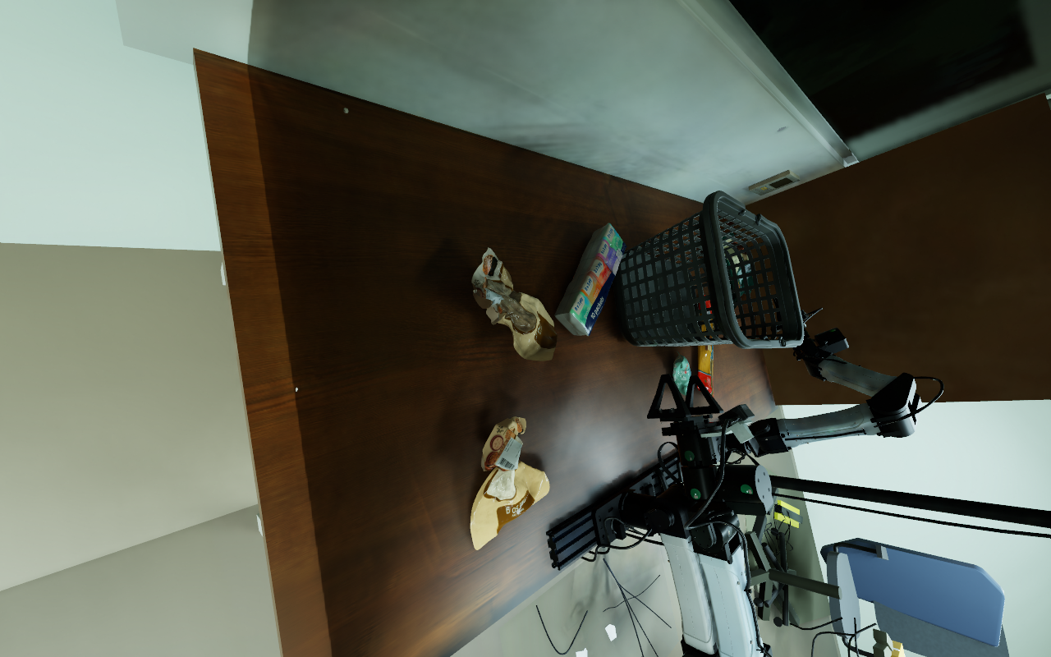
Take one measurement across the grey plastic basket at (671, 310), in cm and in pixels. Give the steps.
True span ≈ 27.7 cm
Edges: (705, 197), (709, 344)
Span in pixels = √((709 - 705)² + (344 - 197)²) = 147 px
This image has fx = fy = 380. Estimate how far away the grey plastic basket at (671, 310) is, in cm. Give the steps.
Distance from the camera = focal length × true span / span in pixels = 380 × 27.7 / 147 = 71.6 cm
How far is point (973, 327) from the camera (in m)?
1.111
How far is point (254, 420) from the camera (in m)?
0.431
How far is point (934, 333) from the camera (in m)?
1.167
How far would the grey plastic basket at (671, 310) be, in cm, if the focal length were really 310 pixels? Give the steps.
Distance from the camera = focal length × true span / span in pixels = 310 × 27.7 / 147 = 58.4 cm
